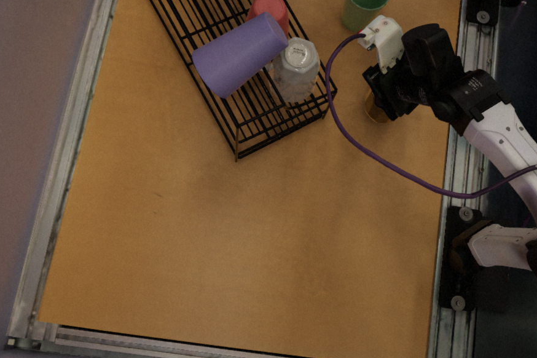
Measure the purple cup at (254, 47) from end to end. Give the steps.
Real span ≈ 14.3 cm
Opposite edges: (202, 79), (283, 30)
Apparent span = √((283 - 202)² + (79 - 30)²) = 95 px
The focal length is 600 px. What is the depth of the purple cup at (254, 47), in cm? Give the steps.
Distance = focal length · real span / apparent span = 600 · 14.3 / 95 = 90.3 cm
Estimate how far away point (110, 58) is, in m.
1.164
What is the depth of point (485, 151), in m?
0.820
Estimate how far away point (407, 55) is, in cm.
87.4
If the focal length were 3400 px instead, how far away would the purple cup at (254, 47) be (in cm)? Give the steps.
Distance = focal length · real span / apparent span = 3400 · 14.3 / 95 = 511.8 cm
